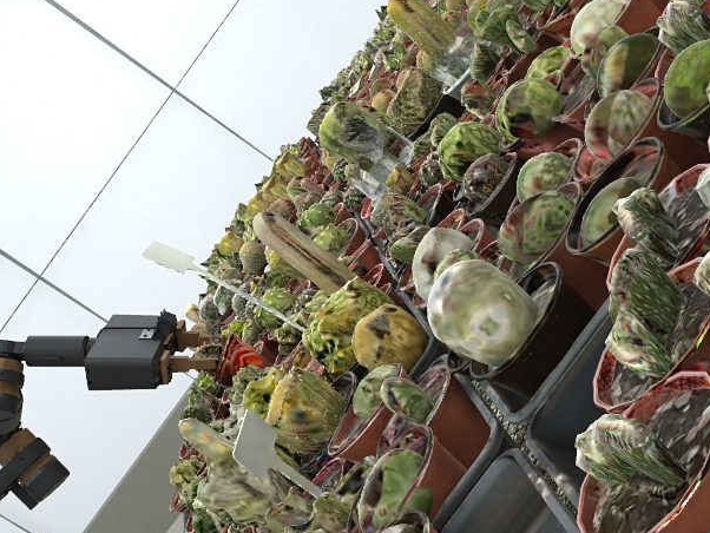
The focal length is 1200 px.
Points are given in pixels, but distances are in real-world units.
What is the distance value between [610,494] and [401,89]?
3.647 ft

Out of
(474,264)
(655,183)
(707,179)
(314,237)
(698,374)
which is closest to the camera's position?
(698,374)

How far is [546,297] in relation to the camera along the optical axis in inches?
32.88

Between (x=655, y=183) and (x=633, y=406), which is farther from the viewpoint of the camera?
(x=655, y=183)

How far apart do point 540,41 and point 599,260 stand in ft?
1.954

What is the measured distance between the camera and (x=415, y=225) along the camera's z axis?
1241 mm

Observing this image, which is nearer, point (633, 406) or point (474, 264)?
point (633, 406)

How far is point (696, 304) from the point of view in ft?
2.079

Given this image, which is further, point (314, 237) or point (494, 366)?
point (314, 237)

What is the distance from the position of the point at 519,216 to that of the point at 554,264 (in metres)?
0.076

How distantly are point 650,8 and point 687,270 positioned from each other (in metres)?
0.524

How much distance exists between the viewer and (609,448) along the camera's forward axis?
55.7 centimetres

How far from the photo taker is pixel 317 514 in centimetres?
92.5

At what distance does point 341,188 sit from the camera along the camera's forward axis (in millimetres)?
2096

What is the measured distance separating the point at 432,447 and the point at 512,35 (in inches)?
25.48

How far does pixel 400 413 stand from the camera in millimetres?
895

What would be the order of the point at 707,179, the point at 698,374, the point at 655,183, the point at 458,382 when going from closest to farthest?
1. the point at 698,374
2. the point at 707,179
3. the point at 655,183
4. the point at 458,382

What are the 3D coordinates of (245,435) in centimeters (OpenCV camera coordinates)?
(-8.6, 13.4, 96.3)

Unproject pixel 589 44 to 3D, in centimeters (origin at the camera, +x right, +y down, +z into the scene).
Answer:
(20.5, -19.5, 104.3)

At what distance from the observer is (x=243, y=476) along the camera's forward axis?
1067mm

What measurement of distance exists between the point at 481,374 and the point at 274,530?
0.264 metres

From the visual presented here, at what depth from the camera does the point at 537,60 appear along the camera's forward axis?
122.5 cm

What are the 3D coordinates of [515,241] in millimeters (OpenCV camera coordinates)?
(120, -19, 894)
